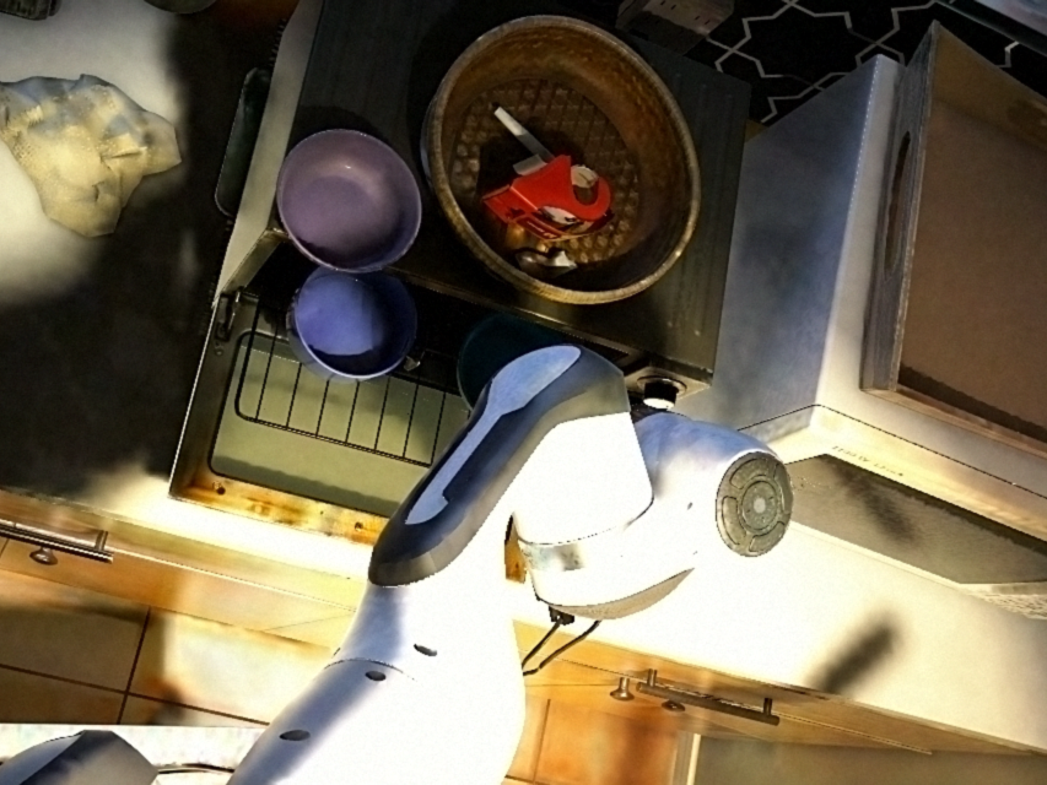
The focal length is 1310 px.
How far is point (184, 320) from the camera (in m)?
1.248
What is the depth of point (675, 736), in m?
2.395
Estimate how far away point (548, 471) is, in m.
0.829
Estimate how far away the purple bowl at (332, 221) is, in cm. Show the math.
Real size ≈ 11.7 cm
Opposite edges: (276, 201), (421, 201)
Size in pixels = 421 - 276 = 145 px
Depth = focal length × real size / size in pixels = 1310 × 11.7 / 145 = 105.7 cm
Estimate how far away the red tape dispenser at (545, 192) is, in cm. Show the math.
Real size ≈ 8.5 cm
Opposite edges: (516, 163), (587, 234)
Size in pixels = √((587 - 516)² + (234 - 163)²) = 100 px
Depth = focal length × real size / size in pixels = 1310 × 8.5 / 100 = 111.3 cm
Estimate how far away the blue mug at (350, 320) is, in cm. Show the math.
Real size ≈ 11.2 cm
Opposite edges: (287, 334), (415, 306)
Size in pixels = √((415 - 287)² + (334 - 306)²) = 131 px
Depth = focal length × real size / size in pixels = 1310 × 11.2 / 131 = 112.0 cm
